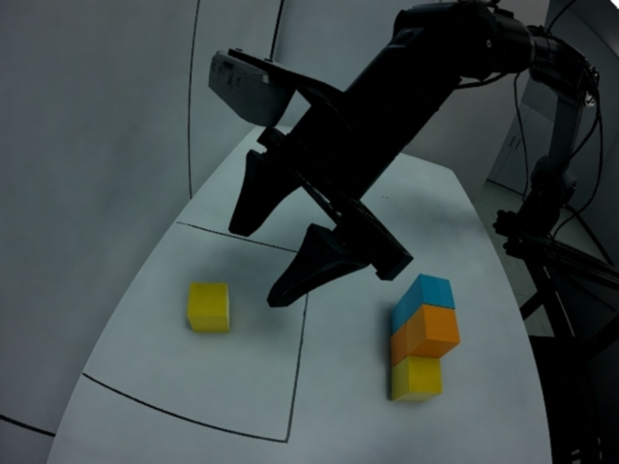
What distance is there between the yellow block at (x=409, y=373) and the orange block at (x=441, y=324)?
(1) 58 millimeters (2) 22 millimeters (3) 35 millimeters (4) 95 millimeters
1
What distance is there between the blue block at (x=397, y=312) and pixel (x=98, y=147)?
(1) 365 millimeters (2) 677 millimeters
1
What distance is there between pixel (x=323, y=14) and pixel (x=54, y=172)?
(1) 663 millimeters (2) 382 millimeters
1
What distance is there between pixel (x=367, y=397) and pixel (x=242, y=437)?
(1) 269 millimeters (2) 132 millimeters
2
What distance is there between pixel (x=347, y=14) and pixel (x=404, y=446)?
(1) 295 millimeters (2) 817 millimeters (3) 491 millimeters
2
What's the depth of the orange block at (x=441, y=324) in this frame?
(1) 450 millimeters (2) 229 millimeters (3) 631 millimeters (4) 321 millimeters
2
Is pixel (x=98, y=147) nearer to the camera than the blue block at (x=397, y=312), or the other way round?
(1) the blue block at (x=397, y=312) (2) pixel (x=98, y=147)
2
